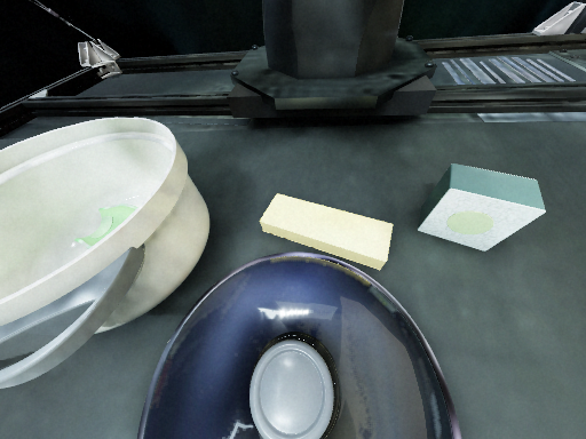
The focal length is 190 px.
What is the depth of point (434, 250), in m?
0.115
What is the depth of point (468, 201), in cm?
9.4
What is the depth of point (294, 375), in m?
0.061
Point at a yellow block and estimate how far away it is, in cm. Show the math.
Position in the image: (339, 239)
Edges: (267, 207), (388, 247)
Span in the image = √((388 − 267)² + (247 − 207)²) = 127 px
True span ≈ 7.6 cm
Distance = focal length × true span ÷ span in the image = 190 × 7.6 ÷ 127 = 11.4 cm
